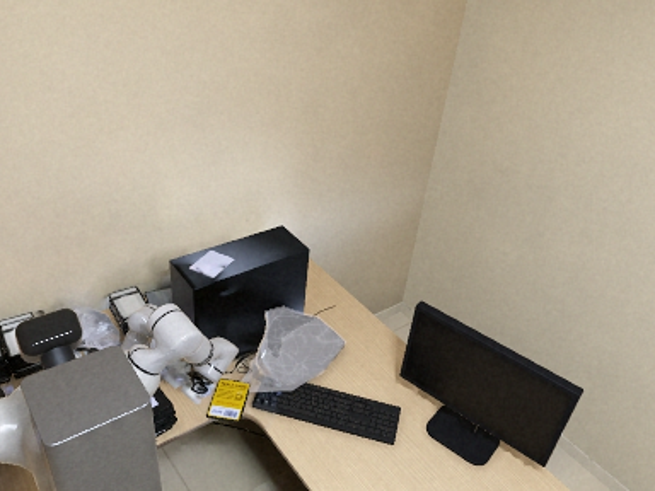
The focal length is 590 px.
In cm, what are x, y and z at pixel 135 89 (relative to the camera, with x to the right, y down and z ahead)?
(-56.9, -46.3, 174.4)

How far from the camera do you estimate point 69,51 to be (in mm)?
1578

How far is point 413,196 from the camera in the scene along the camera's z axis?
286.8 centimetres

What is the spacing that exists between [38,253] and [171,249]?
45.3 cm

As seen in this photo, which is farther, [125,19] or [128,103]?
[128,103]

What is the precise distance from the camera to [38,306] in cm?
191.7

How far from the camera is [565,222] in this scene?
232.7 centimetres

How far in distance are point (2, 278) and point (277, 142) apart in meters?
1.015

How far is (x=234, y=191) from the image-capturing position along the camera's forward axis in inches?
85.51

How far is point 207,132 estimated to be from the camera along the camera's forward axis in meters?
1.969

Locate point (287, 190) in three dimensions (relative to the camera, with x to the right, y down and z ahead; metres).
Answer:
(-0.159, -0.219, 2.331)

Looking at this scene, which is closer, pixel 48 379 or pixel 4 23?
pixel 48 379

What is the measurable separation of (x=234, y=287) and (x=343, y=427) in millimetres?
519

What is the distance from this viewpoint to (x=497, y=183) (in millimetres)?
2542

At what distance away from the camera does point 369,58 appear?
223.9 centimetres

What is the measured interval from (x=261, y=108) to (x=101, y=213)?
64.6cm

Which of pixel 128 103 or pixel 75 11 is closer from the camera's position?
pixel 75 11

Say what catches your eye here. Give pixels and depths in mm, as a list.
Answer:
- yellow box (229,399): 1770 mm
- computer screen (515,399): 1548 mm
- large translucent bag (301,346): 1851 mm
- black keyboard (340,411): 1752 mm
